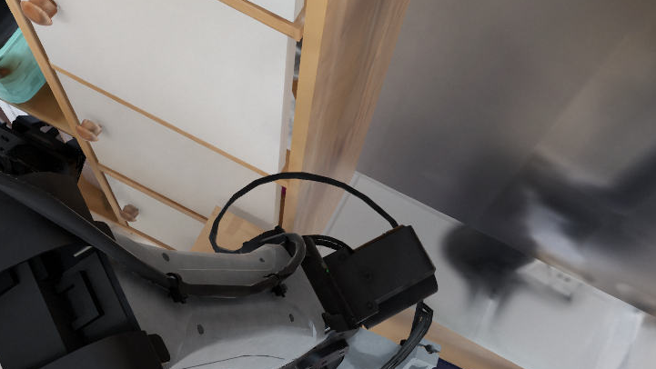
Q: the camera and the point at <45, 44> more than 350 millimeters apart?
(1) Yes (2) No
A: (1) Yes
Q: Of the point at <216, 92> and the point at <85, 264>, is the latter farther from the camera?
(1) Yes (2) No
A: (2) No
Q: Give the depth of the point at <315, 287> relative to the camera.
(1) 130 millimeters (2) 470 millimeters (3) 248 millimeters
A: (2) 470 millimeters
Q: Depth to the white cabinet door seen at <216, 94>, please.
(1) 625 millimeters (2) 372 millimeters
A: (1) 625 millimeters
